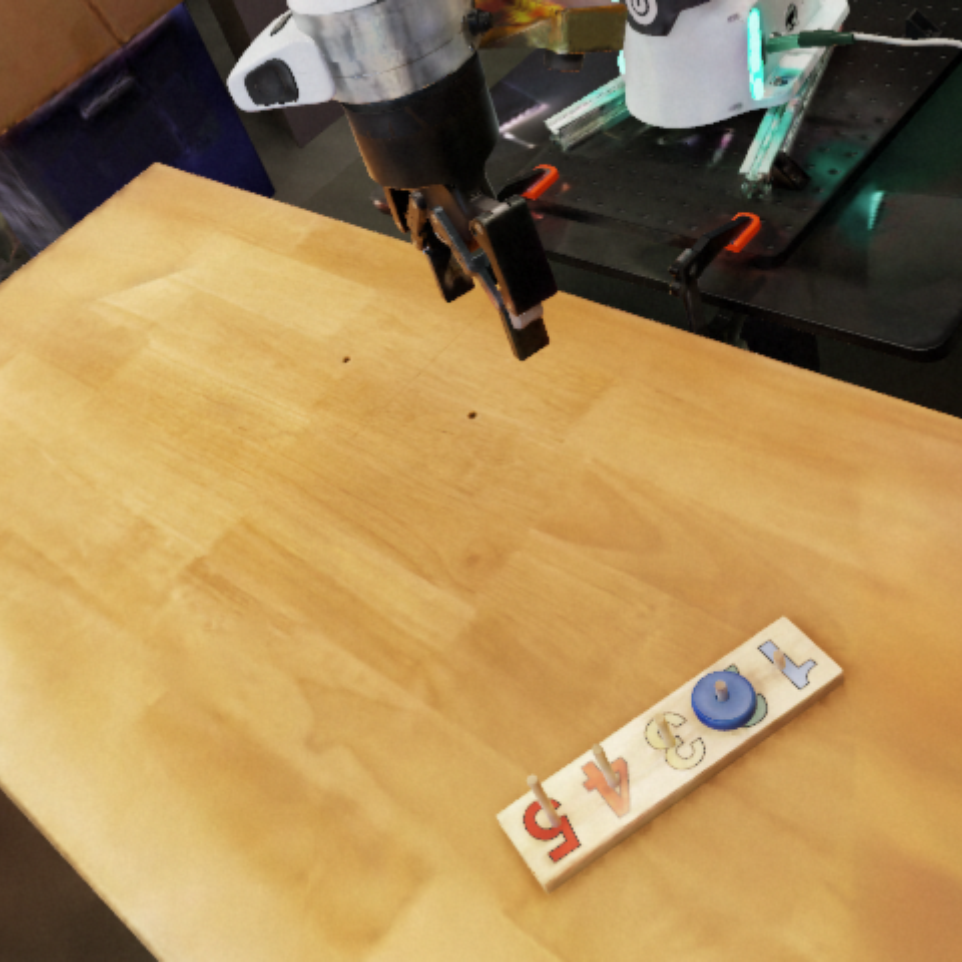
Looking at the picture, what's the actual width of the wooden number board?

About 5.6cm

What's the biggest dimension of the wooden number board?

About 21.7cm

I want to know how far the wooden number board is from the camera.

About 69.0cm

